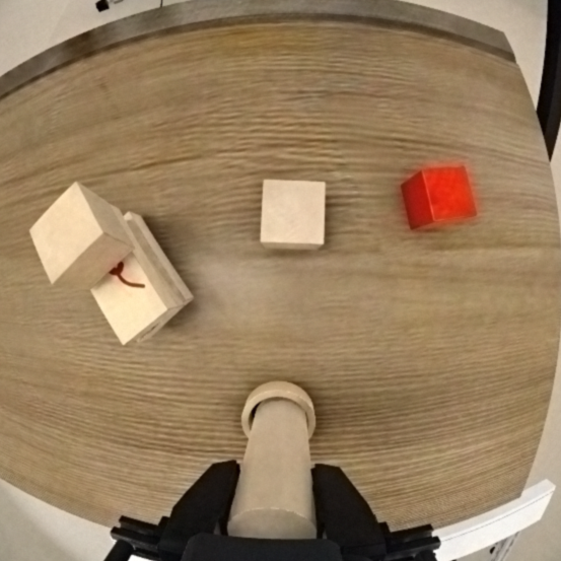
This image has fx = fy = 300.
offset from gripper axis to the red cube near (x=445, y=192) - 3.4 in right, then 5.1 in up
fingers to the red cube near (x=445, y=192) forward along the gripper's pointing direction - 1.2 in
